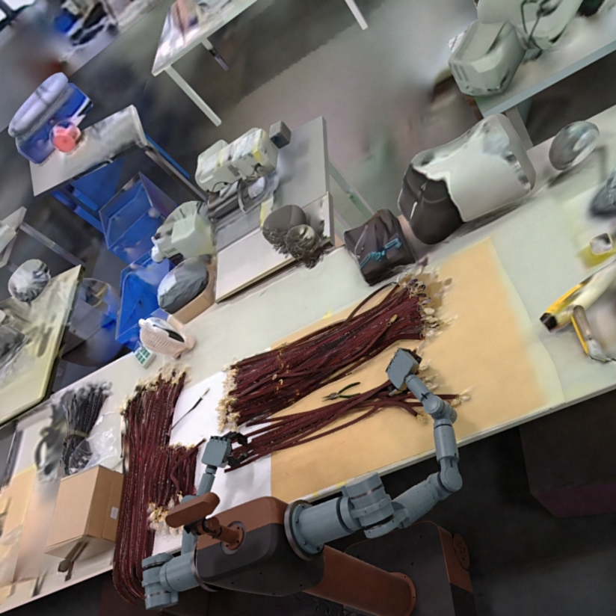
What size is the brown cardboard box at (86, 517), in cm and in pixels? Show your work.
True size: about 45.0 cm
Edges: (76, 562), (99, 464)
Apparent size = sqrt((99 - 76)^2 + (562 - 464)^2) = 101 px
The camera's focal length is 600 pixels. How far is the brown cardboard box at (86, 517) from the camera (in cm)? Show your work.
Distance = focal length * true size / apparent size = 600 * 45.0 / 101 = 267.3 cm
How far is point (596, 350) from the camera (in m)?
1.788
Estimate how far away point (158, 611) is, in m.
2.910
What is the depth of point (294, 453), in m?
2.293
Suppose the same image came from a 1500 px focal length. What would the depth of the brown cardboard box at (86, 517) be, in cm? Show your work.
Distance = focal length * true size / apparent size = 1500 * 45.0 / 101 = 668.3 cm
